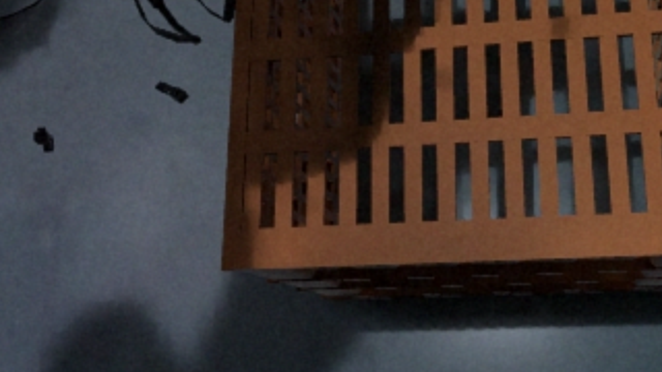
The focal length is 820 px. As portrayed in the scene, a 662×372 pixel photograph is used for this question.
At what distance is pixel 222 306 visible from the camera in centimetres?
87.2

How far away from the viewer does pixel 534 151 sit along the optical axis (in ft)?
2.672

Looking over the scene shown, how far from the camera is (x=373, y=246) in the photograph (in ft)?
1.816

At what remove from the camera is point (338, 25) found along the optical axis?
33.78 inches

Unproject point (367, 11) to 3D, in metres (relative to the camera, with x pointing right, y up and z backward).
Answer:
(0.042, 0.192, -0.898)

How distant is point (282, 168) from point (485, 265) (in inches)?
6.74

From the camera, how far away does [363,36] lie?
1.932ft

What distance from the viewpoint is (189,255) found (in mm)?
894

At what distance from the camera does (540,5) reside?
558mm

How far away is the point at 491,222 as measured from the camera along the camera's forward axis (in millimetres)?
535

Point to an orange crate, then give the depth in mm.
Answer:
[296, 52], 600 mm

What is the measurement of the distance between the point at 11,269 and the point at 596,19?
0.694 m

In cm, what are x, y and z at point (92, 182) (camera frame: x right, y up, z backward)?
(-25.8, 0.4, -94.4)
